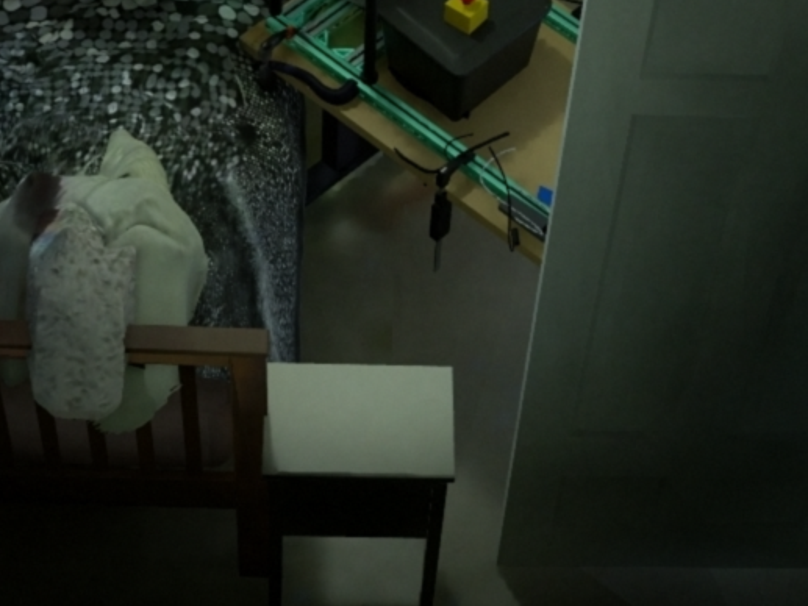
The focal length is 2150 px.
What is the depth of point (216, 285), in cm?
459.4
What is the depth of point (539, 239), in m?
4.609
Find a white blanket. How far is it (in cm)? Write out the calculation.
Position in the image: (114, 263)
Edges: (32, 173), (154, 412)
Size in pixels = sqrt((154 - 32)**2 + (412 - 173)**2) = 268 px
Physical size ~ 56.3 cm
Distance = focal length * physical size / size in pixels = 2150 * 56.3 / 268 = 451.7 cm
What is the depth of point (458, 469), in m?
5.237
